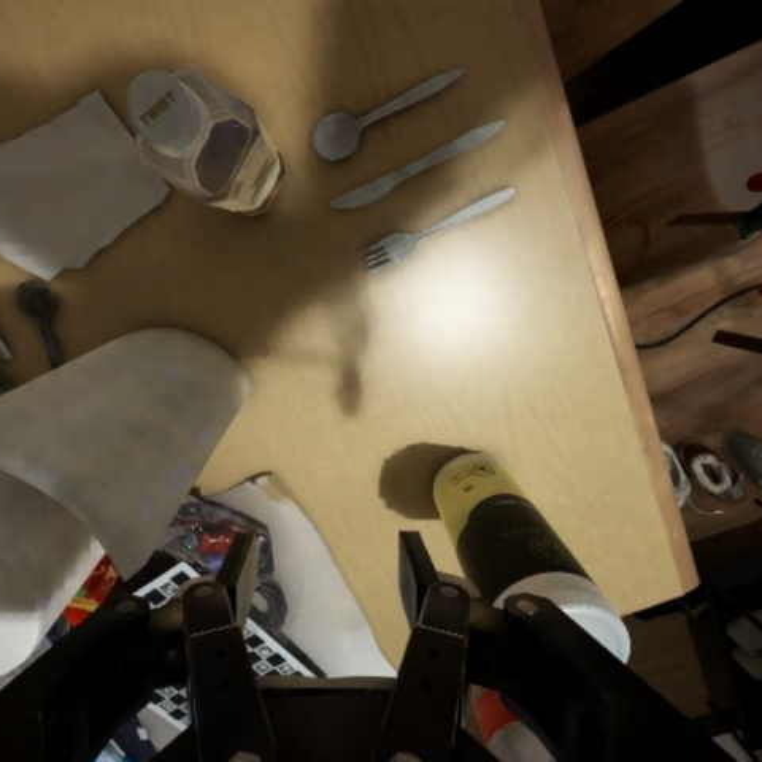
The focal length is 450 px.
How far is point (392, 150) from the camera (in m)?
0.397
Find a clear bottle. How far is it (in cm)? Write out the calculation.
Position in the image: (245, 154)
Edges: (184, 191), (242, 100)
Apparent size = sqrt((242 - 184)**2 + (191 - 100)**2) = 108 px
Physical size ~ 5.8 cm
Distance = focal length * physical size / apparent size = 450 * 5.8 / 108 = 24.2 cm
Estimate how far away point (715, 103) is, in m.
1.046
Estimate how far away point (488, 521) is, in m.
0.373
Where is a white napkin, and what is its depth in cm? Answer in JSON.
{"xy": [30, 219], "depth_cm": 41.5}
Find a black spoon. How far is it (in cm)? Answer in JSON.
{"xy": [38, 304], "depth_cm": 43.9}
